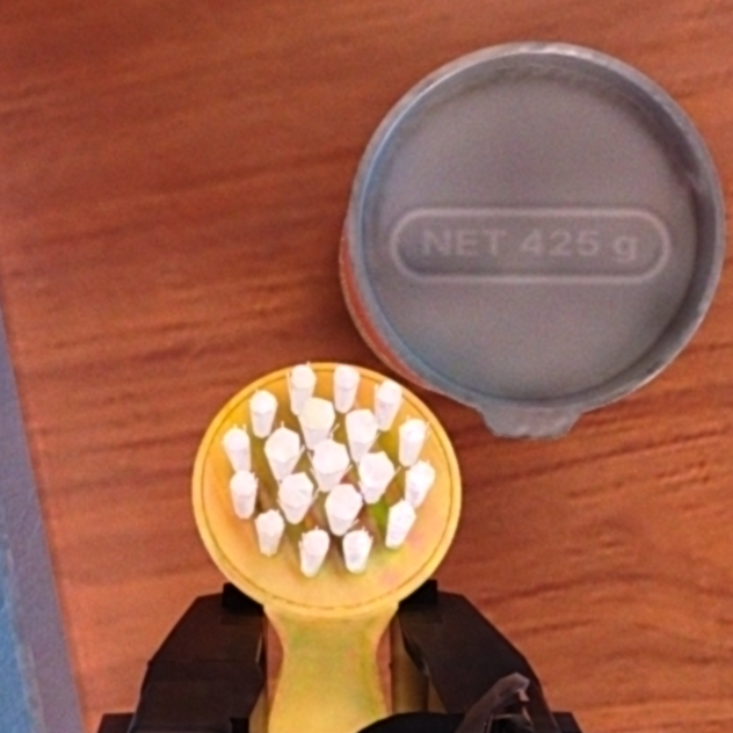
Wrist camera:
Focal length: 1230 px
The spot at pixel (276, 172): less than 0.2 m from camera? -> no
The red tomato sauce can at pixel (531, 314): less than 0.1 m from camera? -> no
The yellow brush at pixel (349, 536): less than 0.07 m from camera? -> no
